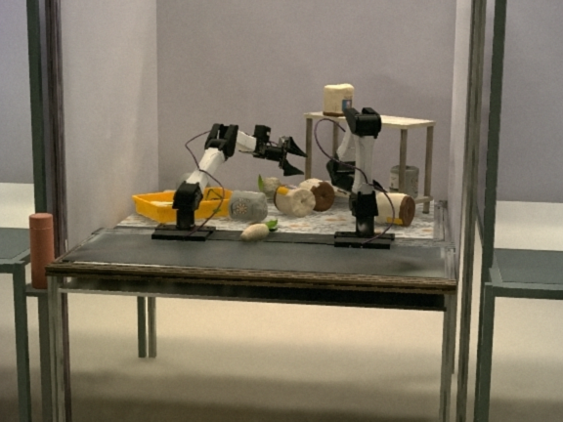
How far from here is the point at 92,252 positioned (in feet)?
10.342

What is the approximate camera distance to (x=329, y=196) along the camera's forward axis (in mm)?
3786

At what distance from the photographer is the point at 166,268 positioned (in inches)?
118.11

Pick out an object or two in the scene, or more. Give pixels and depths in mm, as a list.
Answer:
- beige paper roll (332, 97): 3795 mm
- gray paper roll (252, 210): 3559 mm
- white radish (247, 233): 3279 mm

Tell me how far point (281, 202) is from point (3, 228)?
0.985m

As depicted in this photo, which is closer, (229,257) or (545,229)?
(229,257)

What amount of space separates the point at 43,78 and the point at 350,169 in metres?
1.071

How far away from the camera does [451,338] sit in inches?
113.20

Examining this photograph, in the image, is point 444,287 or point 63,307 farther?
point 63,307

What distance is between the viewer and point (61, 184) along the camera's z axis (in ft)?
10.361

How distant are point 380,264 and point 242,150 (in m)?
0.950

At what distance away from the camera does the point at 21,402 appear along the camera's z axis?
310.4 cm

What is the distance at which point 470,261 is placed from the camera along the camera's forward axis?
301.0 cm

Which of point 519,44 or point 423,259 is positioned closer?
point 423,259

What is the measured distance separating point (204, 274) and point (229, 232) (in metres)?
0.509

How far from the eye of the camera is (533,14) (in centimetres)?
387.5

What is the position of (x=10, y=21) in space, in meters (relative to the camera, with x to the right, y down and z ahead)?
(-1.129, -0.787, 4.187)

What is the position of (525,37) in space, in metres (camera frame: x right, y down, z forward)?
(0.955, -0.679, 3.896)
